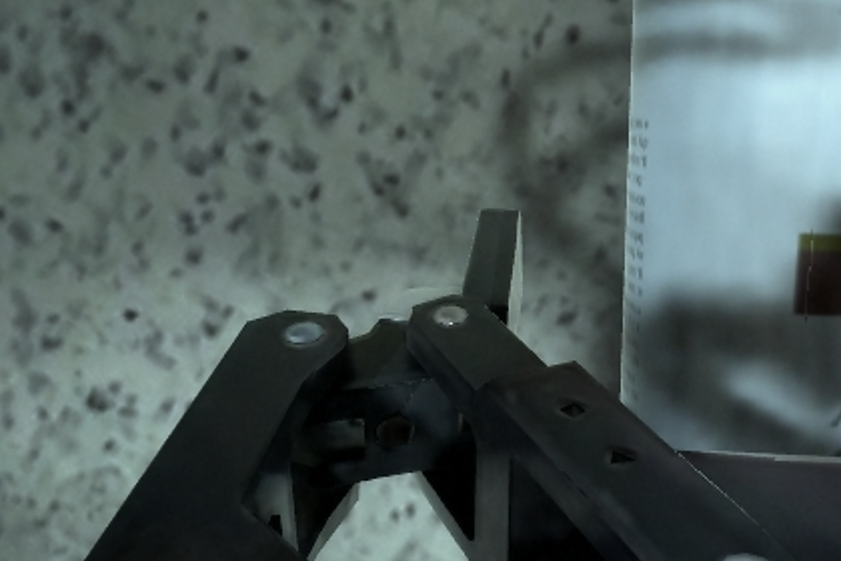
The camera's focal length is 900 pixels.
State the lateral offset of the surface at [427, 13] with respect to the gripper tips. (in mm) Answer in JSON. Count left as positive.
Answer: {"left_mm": 55}
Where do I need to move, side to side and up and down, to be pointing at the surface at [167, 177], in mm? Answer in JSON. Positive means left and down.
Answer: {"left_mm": 107, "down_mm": -10}
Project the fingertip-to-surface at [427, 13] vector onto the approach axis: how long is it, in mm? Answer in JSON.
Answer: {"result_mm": 15}
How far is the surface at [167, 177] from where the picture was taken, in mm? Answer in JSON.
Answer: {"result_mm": 177}
